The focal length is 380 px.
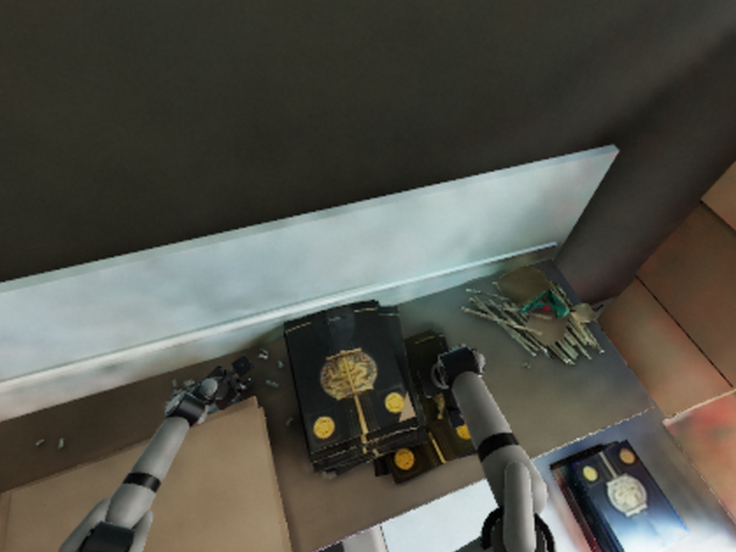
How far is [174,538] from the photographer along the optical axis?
942mm

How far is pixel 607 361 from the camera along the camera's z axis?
44.92 inches

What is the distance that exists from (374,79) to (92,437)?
1187mm

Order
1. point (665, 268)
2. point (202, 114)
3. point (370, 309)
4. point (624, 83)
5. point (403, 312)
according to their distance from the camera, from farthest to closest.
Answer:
point (665, 268) > point (403, 312) > point (370, 309) > point (624, 83) > point (202, 114)

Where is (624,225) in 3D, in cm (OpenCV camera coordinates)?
(104.0, -20.5, 140.5)

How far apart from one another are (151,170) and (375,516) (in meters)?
0.926

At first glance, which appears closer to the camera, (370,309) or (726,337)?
(370,309)

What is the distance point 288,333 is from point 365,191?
49.4 centimetres

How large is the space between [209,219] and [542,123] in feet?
2.581

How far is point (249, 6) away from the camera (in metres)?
0.557

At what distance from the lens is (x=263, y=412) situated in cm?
109.3

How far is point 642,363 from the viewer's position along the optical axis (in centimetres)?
176.0

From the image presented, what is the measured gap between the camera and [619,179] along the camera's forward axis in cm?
114.3

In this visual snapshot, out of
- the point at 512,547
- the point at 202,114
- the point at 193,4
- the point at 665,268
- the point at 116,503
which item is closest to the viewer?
the point at 512,547

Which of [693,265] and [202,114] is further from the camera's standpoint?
[693,265]

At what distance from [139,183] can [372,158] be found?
43.5 cm

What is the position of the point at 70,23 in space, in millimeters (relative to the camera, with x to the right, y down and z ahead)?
(-367, -319, 532)

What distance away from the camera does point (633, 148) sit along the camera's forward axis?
1.035 metres

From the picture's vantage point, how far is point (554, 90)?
80.0 centimetres

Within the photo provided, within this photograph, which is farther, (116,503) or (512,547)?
(116,503)

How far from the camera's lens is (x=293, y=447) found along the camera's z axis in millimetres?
1075

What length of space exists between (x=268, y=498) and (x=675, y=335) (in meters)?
1.732

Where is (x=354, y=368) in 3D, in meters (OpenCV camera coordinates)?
(-0.024, 0.261, 1.075)
